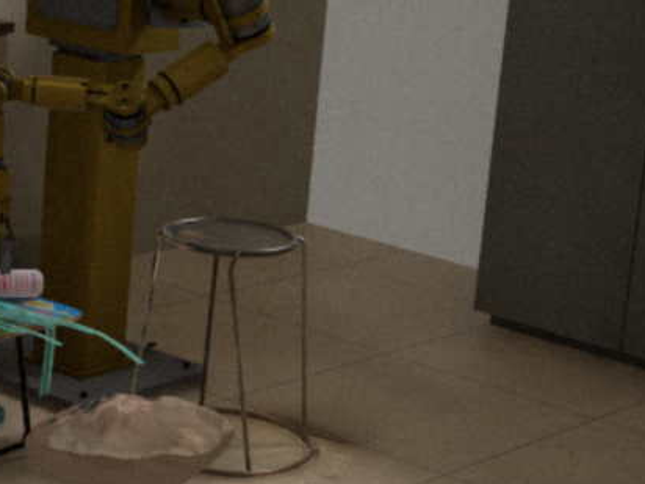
What's the depth of the metal stool at [226, 232] in this frame in m?
Around 4.51 m.
From the camera, how far is pixel [581, 68] in m?
It's about 5.36 m away.
Does pixel [493, 309] fall at a range of less than 9 m from the camera?
yes
Can you tell me which is farther away, pixel [0, 279] or pixel [589, 350]?
Pixel [589, 350].
If I'm looking through this camera, how far away is pixel [534, 320] in m?
Its depth is about 5.55 m.
camera to pixel [608, 326] distance pls
[m]
Depth: 5.42 m.
